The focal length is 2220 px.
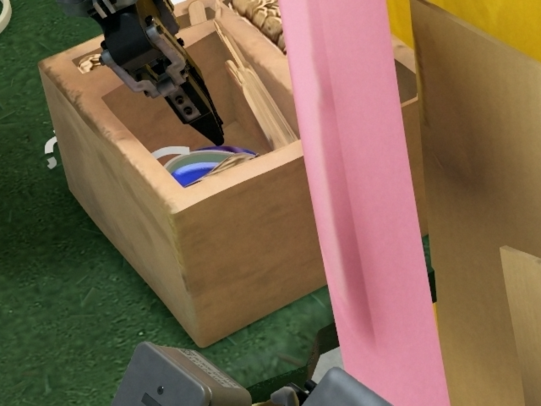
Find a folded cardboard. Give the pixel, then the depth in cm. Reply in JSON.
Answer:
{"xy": [540, 314], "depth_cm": 126.4}

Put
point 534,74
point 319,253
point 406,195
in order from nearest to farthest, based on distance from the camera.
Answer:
point 534,74 < point 406,195 < point 319,253

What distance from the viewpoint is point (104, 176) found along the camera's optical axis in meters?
1.390

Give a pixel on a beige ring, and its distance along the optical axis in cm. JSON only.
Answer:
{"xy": [1, 22], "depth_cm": 165.4}

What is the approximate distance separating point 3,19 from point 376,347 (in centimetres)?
48.3

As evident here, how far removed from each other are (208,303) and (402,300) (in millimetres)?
122

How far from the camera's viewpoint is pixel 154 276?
4.557 ft

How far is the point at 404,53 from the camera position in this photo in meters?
1.379

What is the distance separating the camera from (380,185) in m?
1.268

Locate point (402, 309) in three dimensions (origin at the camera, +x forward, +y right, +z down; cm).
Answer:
(130.7, 7.8, 6.3)

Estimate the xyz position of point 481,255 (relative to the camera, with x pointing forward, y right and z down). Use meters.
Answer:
(1.335, 0.127, 0.031)

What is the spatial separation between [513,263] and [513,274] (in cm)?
1.1

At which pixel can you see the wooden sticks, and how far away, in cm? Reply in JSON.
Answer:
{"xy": [258, 100], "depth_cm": 140.2}

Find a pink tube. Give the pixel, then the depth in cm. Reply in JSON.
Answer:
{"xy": [394, 301], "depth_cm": 130.3}

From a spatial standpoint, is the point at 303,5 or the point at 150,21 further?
the point at 150,21

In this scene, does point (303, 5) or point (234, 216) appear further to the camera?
point (234, 216)

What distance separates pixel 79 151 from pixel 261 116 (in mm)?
121

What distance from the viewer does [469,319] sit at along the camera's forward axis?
138.7 centimetres

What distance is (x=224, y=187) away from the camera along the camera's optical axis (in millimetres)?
1305

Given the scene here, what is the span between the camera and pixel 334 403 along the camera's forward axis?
912 mm

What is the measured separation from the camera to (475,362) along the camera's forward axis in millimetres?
1410
